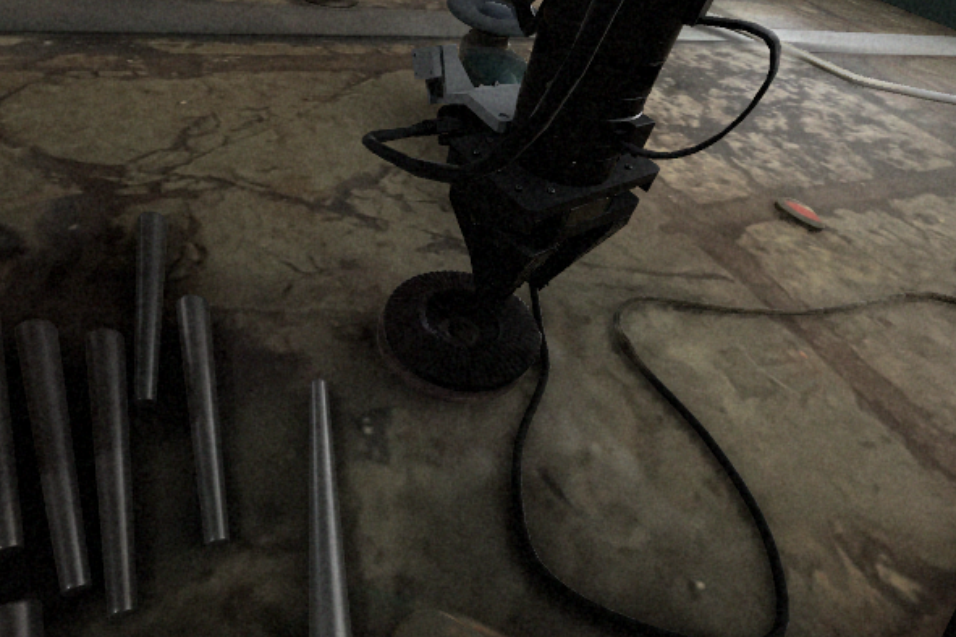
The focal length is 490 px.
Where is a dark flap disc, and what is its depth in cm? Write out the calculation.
Pixel: (411, 320)
Edge pixels: (388, 299), (530, 365)
Span in the image = √((530 - 388)² + (365 - 299)²) = 157 px
Physical span ≈ 10.2 cm
Distance = focal length × physical span / span in the image = 490 × 10.2 / 157 = 31.8 cm
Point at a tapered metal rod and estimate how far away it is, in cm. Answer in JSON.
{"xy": [324, 513], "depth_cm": 23.4}
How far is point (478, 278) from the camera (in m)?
0.309
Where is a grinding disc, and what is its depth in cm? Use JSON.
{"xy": [452, 395], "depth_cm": 30.1}
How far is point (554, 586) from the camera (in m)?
0.242
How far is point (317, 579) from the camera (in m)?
0.215
